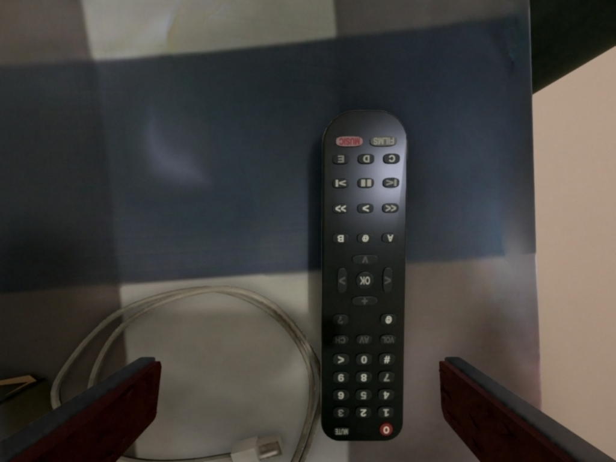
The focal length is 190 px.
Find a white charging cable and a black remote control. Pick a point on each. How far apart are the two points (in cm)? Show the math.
White charging cable: at (55, 403), depth ≈ 13.8 cm
Black remote control: at (349, 403), depth ≈ 12.1 cm
Offset across the image ≈ 21.4 cm
Depth offset = 13.8 - 12.1 = 1.7 cm
Distance = sqrt(offset across the image^2 + depth offset^2) = sqrt(21.4^2 + 1.7^2) = 21.5 cm
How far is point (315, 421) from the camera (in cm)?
13.7
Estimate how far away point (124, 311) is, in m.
0.13
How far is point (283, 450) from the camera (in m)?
0.14
